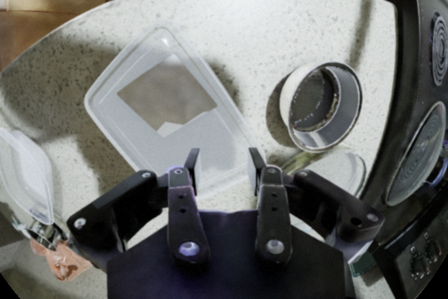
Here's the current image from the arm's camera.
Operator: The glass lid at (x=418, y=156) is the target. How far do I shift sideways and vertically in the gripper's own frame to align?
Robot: 414 mm to the right, 50 mm down
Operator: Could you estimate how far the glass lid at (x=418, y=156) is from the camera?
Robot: About 204 mm
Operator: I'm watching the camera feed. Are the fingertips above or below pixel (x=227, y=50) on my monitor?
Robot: Below
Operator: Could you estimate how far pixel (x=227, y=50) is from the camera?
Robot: About 181 mm
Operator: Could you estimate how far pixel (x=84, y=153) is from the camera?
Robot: About 218 mm
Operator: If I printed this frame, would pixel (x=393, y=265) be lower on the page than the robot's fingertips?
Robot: Yes
